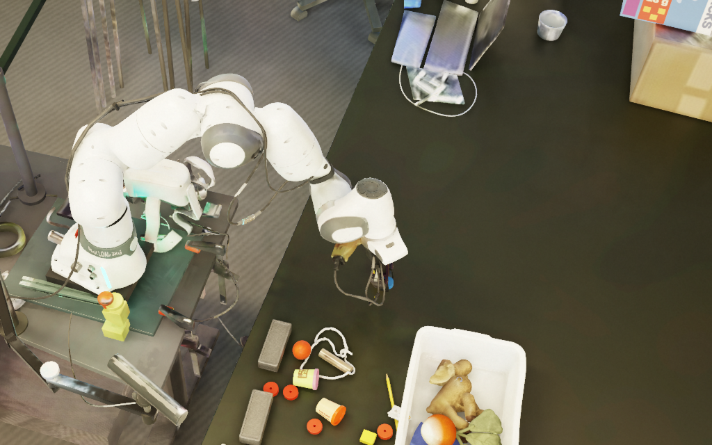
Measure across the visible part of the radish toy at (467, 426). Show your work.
Real size ≈ 19.4 cm
Opposite edges: (421, 426), (501, 426)
Apparent size = 501 − 421 = 80 px
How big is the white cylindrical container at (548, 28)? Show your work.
Real size ≈ 10.3 cm
Opposite edges: (549, 41), (554, 10)
Apparent size = √((554 − 549)² + (41 − 10)²) = 31 px
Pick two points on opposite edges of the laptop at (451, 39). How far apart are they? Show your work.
Real size ≈ 12.0 cm
Opposite edges: (434, 34), (469, 45)
Apparent size = √((469 − 434)² + (45 − 34)²) = 37 px
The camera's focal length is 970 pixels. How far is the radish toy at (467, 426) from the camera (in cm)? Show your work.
Distance = focal length × real size ÷ apparent size = 970 × 19.4 ÷ 80 = 235.2 cm
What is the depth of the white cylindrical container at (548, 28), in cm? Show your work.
Distance = focal length × real size ÷ apparent size = 970 × 10.3 ÷ 31 = 322.3 cm
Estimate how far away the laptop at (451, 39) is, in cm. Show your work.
Distance = focal length × real size ÷ apparent size = 970 × 12.0 ÷ 37 = 314.6 cm
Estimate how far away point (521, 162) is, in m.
2.83
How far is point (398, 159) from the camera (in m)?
2.80
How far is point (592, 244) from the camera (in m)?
2.66
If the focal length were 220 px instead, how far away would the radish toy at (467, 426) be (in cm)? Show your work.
Distance = focal length × real size ÷ apparent size = 220 × 19.4 ÷ 80 = 53.4 cm
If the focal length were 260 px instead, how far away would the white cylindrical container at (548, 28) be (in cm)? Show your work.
Distance = focal length × real size ÷ apparent size = 260 × 10.3 ÷ 31 = 86.4 cm
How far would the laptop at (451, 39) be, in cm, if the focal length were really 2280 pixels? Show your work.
Distance = focal length × real size ÷ apparent size = 2280 × 12.0 ÷ 37 = 739.5 cm
